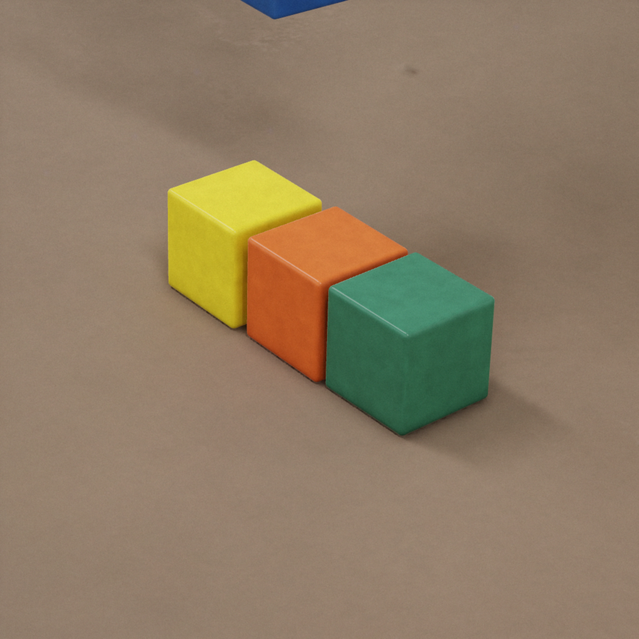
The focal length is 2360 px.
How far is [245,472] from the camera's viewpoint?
0.94 metres

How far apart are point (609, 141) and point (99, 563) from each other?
0.43 metres

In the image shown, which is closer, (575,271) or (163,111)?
(575,271)

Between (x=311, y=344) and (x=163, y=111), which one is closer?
(x=311, y=344)

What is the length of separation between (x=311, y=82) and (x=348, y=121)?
0.05 metres

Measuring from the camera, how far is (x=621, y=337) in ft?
3.42

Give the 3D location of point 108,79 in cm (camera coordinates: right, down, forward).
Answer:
(-11.2, -12.7, 125.3)

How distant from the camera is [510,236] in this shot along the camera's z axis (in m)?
1.12

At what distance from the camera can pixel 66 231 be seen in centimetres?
111.0

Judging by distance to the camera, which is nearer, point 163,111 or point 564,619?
point 564,619

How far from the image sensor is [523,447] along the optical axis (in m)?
0.96

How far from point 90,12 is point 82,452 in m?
0.44

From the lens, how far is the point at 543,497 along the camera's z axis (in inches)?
36.81

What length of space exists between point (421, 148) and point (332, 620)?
0.39m

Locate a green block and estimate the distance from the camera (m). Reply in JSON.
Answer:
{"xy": [422, 340], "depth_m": 0.949}

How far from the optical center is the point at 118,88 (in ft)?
4.08

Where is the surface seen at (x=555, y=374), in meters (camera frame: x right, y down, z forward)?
(0.101, 0.024, 1.013)

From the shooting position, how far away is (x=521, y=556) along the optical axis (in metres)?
0.90
